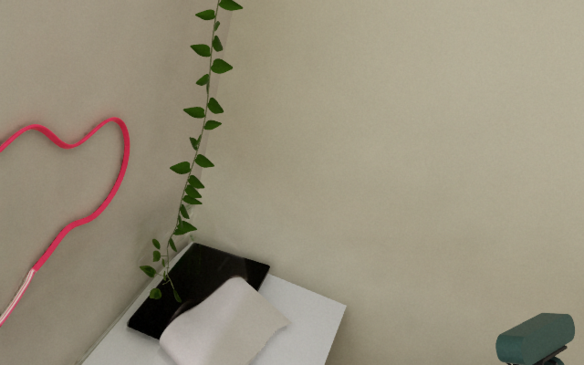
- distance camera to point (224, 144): 1.61m
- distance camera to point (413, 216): 1.52m
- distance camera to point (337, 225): 1.61m
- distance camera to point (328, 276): 1.68m
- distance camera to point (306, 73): 1.45m
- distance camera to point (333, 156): 1.52m
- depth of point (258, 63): 1.48m
